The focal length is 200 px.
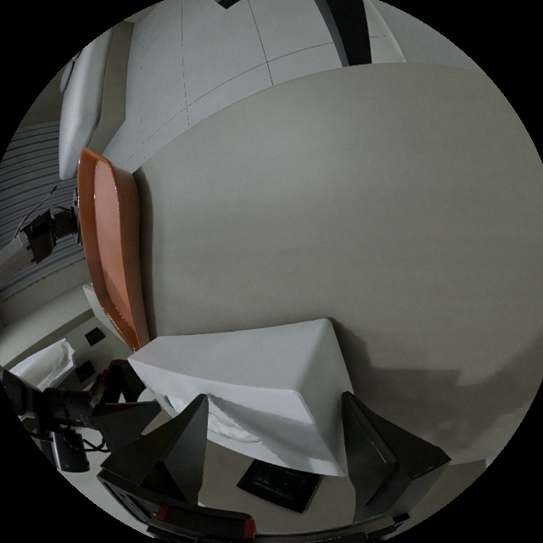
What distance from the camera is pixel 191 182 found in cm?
13.8

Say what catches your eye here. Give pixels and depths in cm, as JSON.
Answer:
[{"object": "orange tray", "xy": [116, 248], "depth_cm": 25.1}, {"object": "white tissue box", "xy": [256, 408], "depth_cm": 9.0}, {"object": "black wall socket", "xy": [308, 489], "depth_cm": 18.0}]

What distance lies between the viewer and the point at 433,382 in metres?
0.105

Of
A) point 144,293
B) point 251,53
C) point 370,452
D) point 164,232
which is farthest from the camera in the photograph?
point 251,53

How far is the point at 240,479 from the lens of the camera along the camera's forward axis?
0.685ft

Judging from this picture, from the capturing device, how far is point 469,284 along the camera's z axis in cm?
7.6

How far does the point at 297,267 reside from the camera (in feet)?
0.411

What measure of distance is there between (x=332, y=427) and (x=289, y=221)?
0.125 meters

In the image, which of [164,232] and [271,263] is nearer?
[271,263]

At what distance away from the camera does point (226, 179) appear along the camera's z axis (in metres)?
0.124

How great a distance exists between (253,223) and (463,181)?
0.128 m

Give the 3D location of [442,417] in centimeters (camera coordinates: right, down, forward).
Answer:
(16.8, 14.3, 10.8)

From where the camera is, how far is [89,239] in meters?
0.286

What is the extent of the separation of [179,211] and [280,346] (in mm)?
135

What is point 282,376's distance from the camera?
0.085 metres

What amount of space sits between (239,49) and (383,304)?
1.401m

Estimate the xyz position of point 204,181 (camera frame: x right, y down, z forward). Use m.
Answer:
(-0.050, -0.066, 0.132)

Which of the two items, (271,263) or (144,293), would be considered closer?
(271,263)
